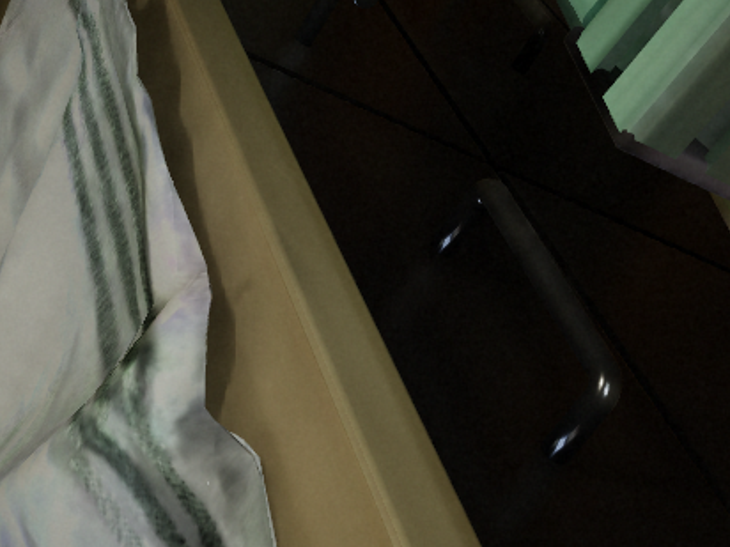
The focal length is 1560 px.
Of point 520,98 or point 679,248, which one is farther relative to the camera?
point 520,98

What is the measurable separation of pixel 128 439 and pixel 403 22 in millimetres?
449

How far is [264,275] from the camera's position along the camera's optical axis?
37.0 centimetres

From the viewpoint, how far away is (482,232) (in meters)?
0.568

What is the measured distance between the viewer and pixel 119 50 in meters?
0.446

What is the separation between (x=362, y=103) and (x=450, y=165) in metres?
0.043

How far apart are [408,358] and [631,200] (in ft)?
1.026

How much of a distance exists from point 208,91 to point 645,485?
0.171 m

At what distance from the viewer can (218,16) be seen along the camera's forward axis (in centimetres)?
49.3

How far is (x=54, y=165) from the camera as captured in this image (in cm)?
47.0

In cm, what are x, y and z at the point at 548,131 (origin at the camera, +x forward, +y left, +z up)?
(74.8, -8.8, 6.8)

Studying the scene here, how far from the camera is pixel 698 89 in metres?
0.320

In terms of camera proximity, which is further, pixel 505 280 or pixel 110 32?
pixel 505 280

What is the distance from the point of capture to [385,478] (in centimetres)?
30.6

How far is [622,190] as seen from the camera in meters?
0.733

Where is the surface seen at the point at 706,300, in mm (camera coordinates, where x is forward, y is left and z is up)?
(657, -144, -11)

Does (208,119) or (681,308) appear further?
(681,308)

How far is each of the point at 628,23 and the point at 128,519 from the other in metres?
0.157

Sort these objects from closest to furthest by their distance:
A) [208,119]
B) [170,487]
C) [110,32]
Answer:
[170,487] → [208,119] → [110,32]

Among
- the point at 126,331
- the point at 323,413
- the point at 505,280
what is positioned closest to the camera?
the point at 323,413

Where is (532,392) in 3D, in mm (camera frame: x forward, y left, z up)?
(469, -50, -36)

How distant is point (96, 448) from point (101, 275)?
0.243ft

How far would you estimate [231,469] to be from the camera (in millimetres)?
343
